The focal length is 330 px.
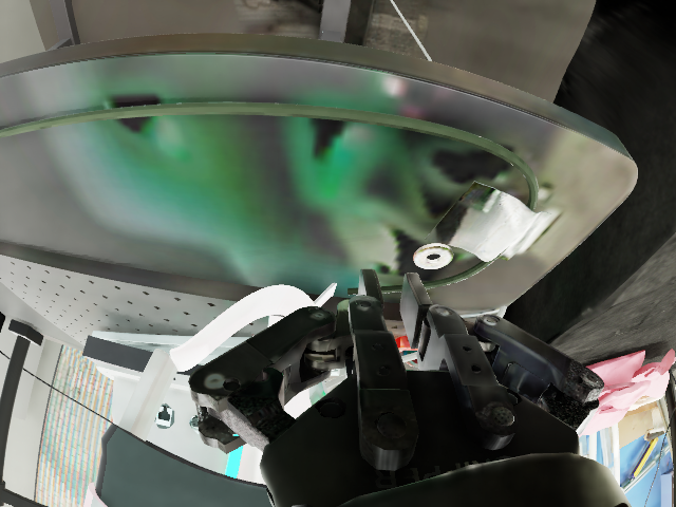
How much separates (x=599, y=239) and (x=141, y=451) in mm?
260

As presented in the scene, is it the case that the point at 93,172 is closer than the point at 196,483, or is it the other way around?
the point at 196,483

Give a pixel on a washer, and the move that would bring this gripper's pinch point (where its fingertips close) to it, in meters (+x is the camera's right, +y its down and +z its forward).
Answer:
(421, 254), offset (0.017, -0.019, -0.002)

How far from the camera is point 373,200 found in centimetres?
14.0

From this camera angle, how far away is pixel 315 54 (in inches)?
3.57

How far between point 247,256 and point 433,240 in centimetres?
10.1

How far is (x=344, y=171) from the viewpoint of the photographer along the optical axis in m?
0.128

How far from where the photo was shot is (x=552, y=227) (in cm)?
14.5

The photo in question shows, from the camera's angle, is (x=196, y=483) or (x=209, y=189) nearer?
(x=196, y=483)

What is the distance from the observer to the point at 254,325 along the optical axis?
23.8cm

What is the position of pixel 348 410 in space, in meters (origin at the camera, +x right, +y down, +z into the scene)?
(0.003, 0.041, 0.080)

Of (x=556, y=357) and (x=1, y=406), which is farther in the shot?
(x=1, y=406)

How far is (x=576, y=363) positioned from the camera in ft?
0.298

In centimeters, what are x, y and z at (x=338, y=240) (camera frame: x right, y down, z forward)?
(0.0, -0.7, 16.6)

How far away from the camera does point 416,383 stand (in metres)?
0.089

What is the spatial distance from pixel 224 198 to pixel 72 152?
3.21 inches

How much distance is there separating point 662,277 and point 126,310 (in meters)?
0.395

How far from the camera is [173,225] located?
0.163 m
